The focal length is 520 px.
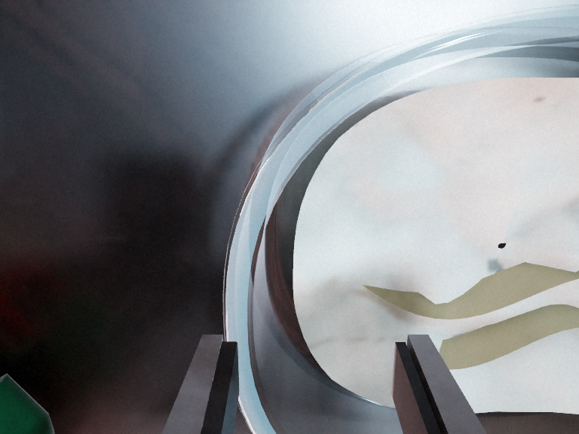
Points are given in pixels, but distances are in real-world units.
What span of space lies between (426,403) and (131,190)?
0.118 metres

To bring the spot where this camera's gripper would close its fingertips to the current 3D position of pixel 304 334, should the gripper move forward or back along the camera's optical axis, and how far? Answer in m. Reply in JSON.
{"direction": "forward", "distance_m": 0.048}

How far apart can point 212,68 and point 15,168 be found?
71 mm

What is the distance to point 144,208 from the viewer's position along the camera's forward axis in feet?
0.556

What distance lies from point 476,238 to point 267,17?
9.2 cm

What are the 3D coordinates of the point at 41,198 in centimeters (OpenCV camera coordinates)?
(-8.0, -0.6, 16.8)

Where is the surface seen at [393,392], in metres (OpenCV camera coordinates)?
(0.021, 0.035, 0.103)

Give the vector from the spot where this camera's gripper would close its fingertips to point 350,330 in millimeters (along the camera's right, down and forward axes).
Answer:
(14, 5, 55)

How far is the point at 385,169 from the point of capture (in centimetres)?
14.7

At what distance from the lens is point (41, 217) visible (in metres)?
0.170

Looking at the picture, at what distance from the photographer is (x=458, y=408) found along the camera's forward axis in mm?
82

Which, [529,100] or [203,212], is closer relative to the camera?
[529,100]

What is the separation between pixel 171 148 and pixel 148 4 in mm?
42

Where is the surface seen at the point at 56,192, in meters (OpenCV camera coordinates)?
(-0.075, -0.008, 0.168)

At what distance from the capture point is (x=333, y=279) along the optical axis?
15.0cm

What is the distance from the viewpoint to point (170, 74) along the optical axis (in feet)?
0.514

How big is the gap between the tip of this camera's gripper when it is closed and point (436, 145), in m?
0.076

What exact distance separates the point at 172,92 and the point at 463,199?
9.4cm

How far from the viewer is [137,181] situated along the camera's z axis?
167 mm

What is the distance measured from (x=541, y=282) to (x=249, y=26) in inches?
4.59

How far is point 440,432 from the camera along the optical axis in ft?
0.256

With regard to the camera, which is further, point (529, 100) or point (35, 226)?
point (35, 226)

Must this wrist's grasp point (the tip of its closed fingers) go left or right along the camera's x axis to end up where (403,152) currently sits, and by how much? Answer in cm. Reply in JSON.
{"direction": "right", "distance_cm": 2.7}

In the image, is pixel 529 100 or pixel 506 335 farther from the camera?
pixel 506 335

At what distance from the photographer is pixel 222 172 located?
166mm
